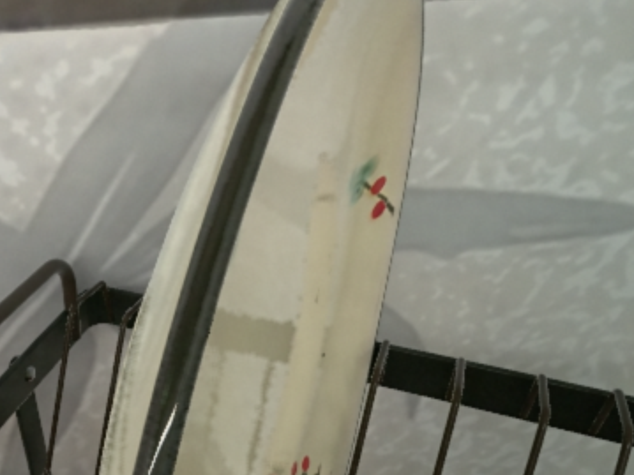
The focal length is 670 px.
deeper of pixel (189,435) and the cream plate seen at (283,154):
The cream plate seen at (283,154).
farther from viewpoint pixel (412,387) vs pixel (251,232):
Pixel (412,387).
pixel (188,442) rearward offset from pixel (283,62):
3.4 centimeters.
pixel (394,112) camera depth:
20.3 centimeters.
